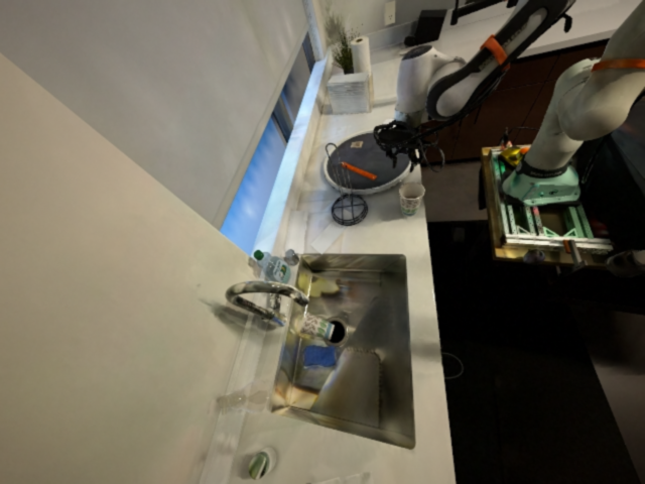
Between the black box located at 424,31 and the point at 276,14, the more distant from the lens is the black box located at 424,31.
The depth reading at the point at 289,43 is 121.1 cm.
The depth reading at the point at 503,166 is 93.2 cm.
